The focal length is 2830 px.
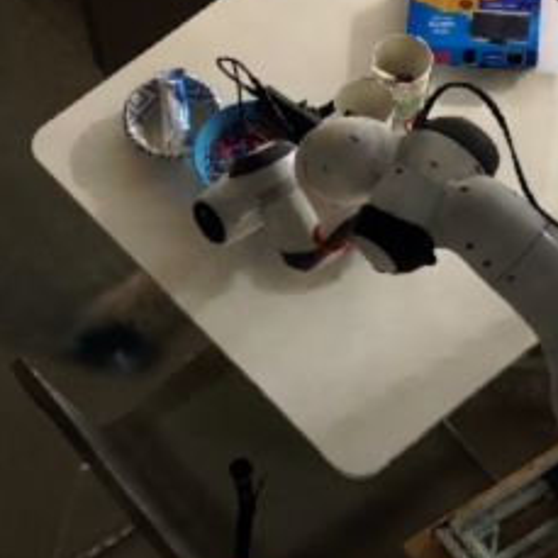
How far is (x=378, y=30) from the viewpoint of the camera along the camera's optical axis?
4295mm

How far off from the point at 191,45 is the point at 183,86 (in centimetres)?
10.8

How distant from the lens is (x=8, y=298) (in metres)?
4.97

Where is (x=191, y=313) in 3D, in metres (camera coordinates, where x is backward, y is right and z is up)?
(-4.072, -0.126, -0.049)

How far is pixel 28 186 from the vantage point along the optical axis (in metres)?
5.08

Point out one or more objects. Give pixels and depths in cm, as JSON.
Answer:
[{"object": "paper coffee cup", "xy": [408, 49], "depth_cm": 417.5}, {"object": "patterned paper bowl", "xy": [140, 101], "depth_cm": 422.7}]

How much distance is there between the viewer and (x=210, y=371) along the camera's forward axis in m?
4.38

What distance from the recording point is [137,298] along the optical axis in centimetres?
495.2

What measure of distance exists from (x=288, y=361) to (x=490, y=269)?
654 millimetres

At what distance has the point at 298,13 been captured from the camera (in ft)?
14.17

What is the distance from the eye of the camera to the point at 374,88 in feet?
13.55

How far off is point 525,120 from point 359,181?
2.353 feet

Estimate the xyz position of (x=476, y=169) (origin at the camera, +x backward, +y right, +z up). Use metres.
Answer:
(-3.513, 0.245, 0.136)

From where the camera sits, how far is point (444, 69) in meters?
4.25
